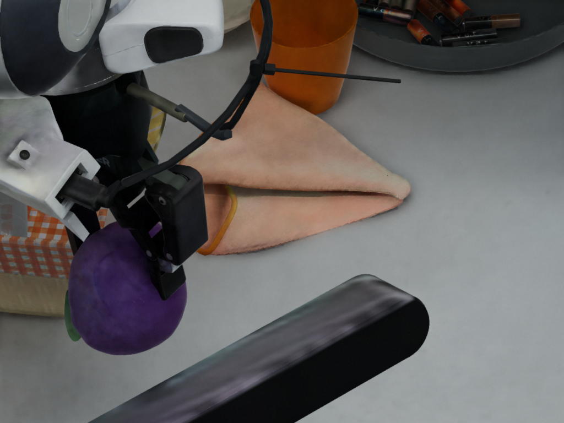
Query: Determine whether the battery @ (377, 13) is positioned at a distance of less than 2.7 m from the camera.
(A) No
(B) Yes
Result: B
Query: In this picture, how far from the camera is the purple toy @ (120, 293)?
(A) 6.25 m
(B) 2.25 m
(C) 3.75 m
(D) 1.35 m
Result: D
Query: Tell me how far into the scene the spot at (423, 229) sits, measured from the camera.
(A) 0.40 m
(B) 1.59 m
(C) 0.80 m
(D) 3.17 m
Result: B
Query: Estimate how far from the lens the spot at (107, 222) is.
(A) 2.49 m
(B) 3.86 m
(C) 1.61 m
Result: C
Query: please estimate depth for the spot at (272, 315)
(A) 0.29 m
(B) 0.51 m
(C) 0.89 m
(D) 1.54 m
Result: D
